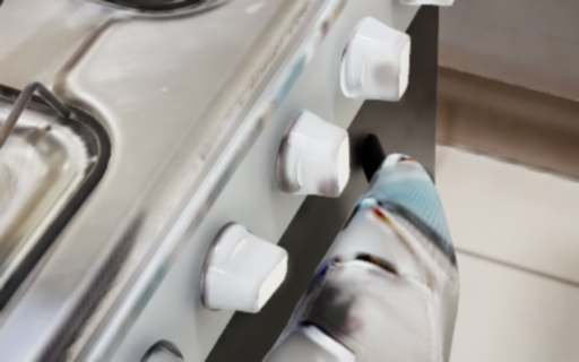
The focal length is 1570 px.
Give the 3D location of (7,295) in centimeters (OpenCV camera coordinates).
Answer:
(-9.6, 3.9, 53.2)

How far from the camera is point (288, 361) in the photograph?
675 millimetres

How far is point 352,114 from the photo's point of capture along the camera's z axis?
2.378ft

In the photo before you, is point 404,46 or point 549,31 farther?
point 549,31

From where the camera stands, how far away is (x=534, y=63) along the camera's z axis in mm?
1509

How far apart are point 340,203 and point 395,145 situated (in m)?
0.077

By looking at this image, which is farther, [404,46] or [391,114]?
[391,114]

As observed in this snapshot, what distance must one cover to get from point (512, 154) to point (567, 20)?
262 millimetres

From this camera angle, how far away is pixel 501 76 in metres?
1.538

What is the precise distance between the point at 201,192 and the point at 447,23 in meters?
0.966

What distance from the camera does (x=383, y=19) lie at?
2.402 ft

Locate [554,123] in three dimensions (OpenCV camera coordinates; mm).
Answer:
(277, -60, 1635)

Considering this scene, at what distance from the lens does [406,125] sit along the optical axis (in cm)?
84.5

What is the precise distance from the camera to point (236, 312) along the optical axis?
0.672 meters

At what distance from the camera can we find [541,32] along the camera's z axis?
1.480m

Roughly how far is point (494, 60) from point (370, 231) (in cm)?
82.7

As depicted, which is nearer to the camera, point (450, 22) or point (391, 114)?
point (391, 114)

